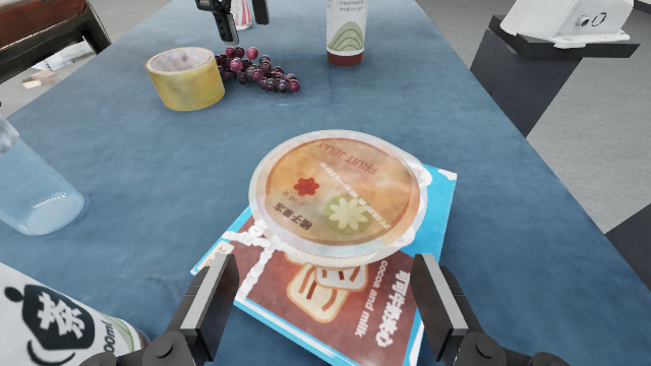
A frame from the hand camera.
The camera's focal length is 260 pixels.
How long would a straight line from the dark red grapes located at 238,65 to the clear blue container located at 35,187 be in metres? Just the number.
0.283

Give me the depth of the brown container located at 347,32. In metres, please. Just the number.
0.422

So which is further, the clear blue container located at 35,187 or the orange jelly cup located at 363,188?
clear blue container

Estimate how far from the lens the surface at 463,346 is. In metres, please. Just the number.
0.083

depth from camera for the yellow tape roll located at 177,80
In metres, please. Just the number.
0.339

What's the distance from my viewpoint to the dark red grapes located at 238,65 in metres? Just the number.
0.400

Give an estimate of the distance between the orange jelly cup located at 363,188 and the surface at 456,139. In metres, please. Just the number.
0.250

